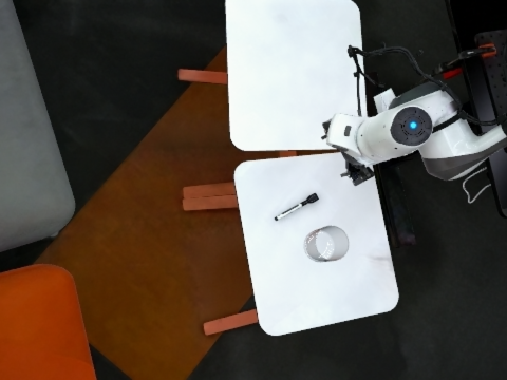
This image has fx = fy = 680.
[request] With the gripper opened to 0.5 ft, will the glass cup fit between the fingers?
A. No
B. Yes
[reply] B
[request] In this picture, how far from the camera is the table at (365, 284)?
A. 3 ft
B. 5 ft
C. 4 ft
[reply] B
